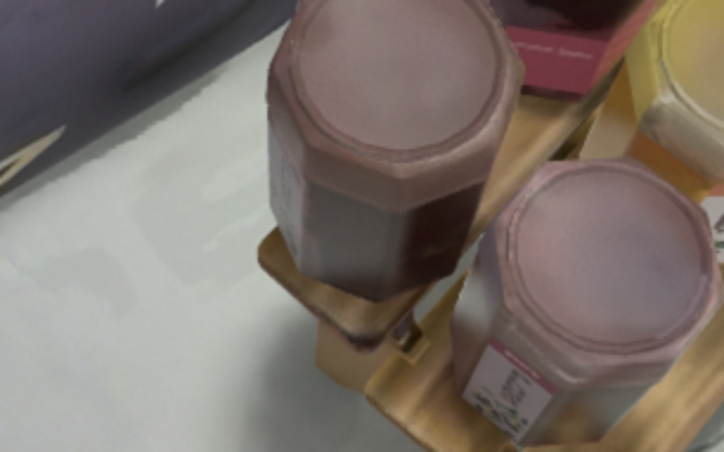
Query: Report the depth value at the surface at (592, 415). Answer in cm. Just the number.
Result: 47.2
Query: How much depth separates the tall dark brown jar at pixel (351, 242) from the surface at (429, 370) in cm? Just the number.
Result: 9.4
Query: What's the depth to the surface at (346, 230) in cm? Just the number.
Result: 42.4
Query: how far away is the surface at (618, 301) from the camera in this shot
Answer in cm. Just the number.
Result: 42.2
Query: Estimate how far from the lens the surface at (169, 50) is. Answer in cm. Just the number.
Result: 59.9
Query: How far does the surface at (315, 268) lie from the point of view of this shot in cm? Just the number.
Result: 46.6
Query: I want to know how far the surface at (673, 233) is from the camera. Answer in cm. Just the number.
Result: 43.1
